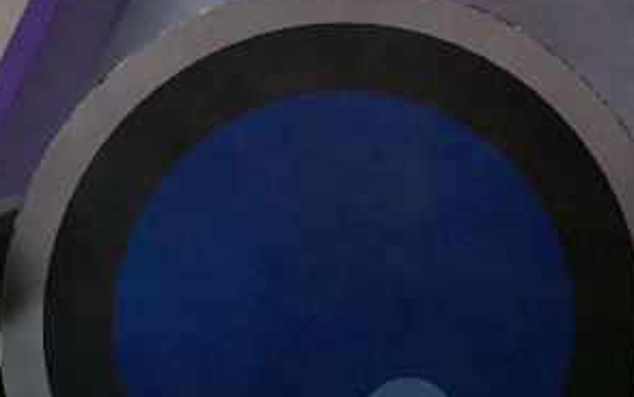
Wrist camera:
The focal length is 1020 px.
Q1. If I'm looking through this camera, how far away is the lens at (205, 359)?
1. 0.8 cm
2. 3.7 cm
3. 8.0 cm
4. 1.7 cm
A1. 3.

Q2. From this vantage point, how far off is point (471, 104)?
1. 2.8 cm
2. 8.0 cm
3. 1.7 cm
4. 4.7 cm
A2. 2.

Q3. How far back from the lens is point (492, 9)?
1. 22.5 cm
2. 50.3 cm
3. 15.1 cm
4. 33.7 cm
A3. 3.

